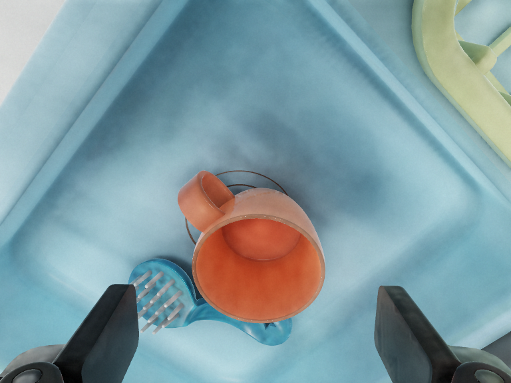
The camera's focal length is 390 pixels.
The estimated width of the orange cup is 5.3 centimeters.
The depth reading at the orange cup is 21.0 centimeters.
